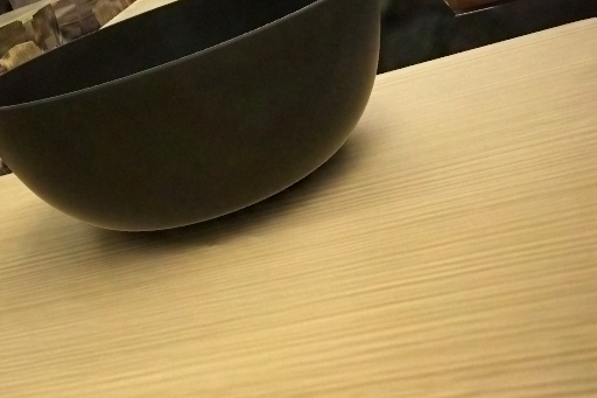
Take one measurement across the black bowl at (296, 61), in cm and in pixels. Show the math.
Actual size ≈ 13.9 cm
Opposite edges: (13, 173), (379, 44)
Size in the image = √((379 - 13)² + (173 - 44)²) = 388 px
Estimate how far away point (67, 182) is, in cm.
28.7
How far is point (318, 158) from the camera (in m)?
0.30
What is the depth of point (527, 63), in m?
0.36
